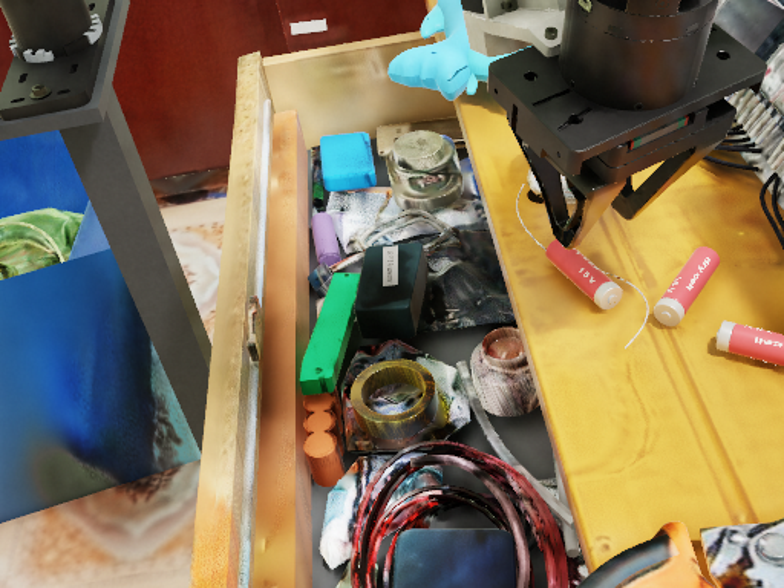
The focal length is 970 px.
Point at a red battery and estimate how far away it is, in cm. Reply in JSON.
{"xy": [699, 277], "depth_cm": 49.3}
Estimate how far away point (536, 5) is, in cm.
44.2
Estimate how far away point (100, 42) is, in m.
0.79
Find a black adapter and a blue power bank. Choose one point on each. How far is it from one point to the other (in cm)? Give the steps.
Black adapter: pixel (385, 270), depth ≈ 68.9 cm
Blue power bank: pixel (340, 167), depth ≈ 82.3 cm
Difference in the image plane ≈ 9.8 cm
Depth difference = 82.3 - 68.9 = 13.4 cm
Distance = sqrt(difference in the image plane^2 + depth difference^2) = sqrt(9.8^2 + 13.4^2) = 16.6 cm
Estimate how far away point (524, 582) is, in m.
0.51
